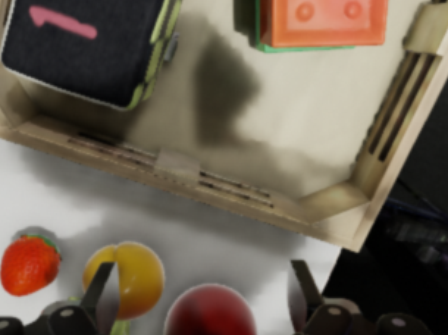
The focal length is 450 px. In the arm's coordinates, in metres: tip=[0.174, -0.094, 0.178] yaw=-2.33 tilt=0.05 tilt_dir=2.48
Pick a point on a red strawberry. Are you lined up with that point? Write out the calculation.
Red strawberry: at (33, 254)
Where the gripper would land: (206, 167)
Gap right in the picture ≈ -0.128 m
Gap up in the picture ≈ -0.057 m
Picture right, in the arm's axes = (cos(yaw), sin(yaw)) = (cos(-2.33), sin(-2.33)) = (-0.688, -0.725)
Picture up, in the arm's axes = (-sin(yaw), cos(yaw)) = (0.725, -0.688)
Move = gap right · picture right + gap up · picture up = -0.128 · (-0.688, -0.725) + (-0.057) · (0.725, -0.688) = (0.047, 0.132) m
New position = tip + move = (0.174, -0.094) + (0.047, 0.132) = (0.221, 0.038) m
Length of the move = √(0.047² + 0.132²) = 0.140 m
Lined up (within 0.02 m)? 0.140 ≥ 0.02, so no
